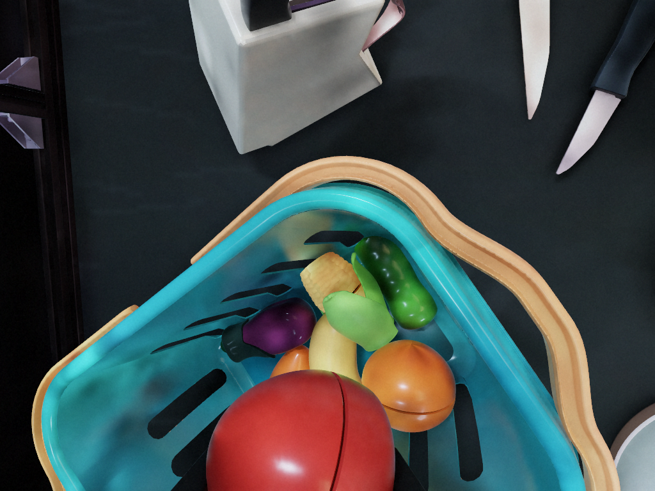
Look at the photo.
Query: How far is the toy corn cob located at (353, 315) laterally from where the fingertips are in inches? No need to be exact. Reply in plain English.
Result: With respect to the gripper tips, the lateral displacement of the toy corn cob located at (353, 315) is 1 inch right.
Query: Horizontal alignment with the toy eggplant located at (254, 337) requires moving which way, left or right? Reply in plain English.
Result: Horizontally, the toy eggplant located at (254, 337) is offset from the gripper to the left.
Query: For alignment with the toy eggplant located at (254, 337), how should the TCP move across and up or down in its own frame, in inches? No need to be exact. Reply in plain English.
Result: In the gripper frame, pointing the fingers straight at the toy eggplant located at (254, 337) calls for a shift of 2 inches left and 2 inches down.
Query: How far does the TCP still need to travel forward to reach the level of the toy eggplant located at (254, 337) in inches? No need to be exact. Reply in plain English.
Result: In the pointing direction, the distance still to close between the jaws and the toy eggplant located at (254, 337) is 6 inches.
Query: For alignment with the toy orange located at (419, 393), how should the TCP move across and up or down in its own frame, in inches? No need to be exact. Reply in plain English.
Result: In the tool frame, pointing the fingers straight at the toy orange located at (419, 393) calls for a shift of 2 inches right and 2 inches down.
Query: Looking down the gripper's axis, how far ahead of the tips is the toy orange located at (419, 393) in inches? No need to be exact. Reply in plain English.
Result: The along-axis distance from the fingertips to the toy orange located at (419, 393) works out to 4 inches.
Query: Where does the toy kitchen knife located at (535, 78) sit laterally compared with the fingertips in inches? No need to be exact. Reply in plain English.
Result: The lateral move that lines the hand up with the toy kitchen knife located at (535, 78) is 5 inches right.
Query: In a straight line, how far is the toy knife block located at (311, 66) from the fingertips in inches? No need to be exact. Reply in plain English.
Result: The distance separating the toy knife block located at (311, 66) from the fingertips is 7 inches.
